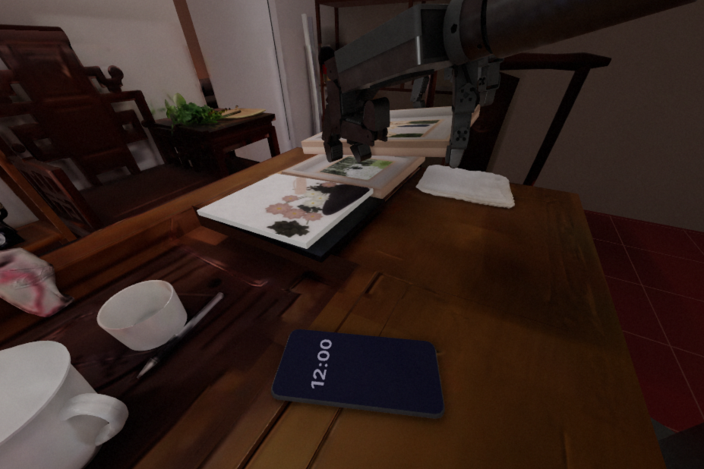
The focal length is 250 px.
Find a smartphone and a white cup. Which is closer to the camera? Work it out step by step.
Smartphone: pixel (409, 368), depth ≈ 23.7 cm
White cup: pixel (155, 301), depth ≈ 35.3 cm
Compare the depths: 23.7 < 35.3
Closer: smartphone
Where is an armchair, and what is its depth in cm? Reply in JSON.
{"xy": [67, 92], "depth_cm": 98.8}
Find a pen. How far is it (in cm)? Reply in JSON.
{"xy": [187, 328], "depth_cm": 33.0}
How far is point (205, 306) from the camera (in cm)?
35.7
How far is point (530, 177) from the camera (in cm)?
79.1
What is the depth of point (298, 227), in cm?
37.6
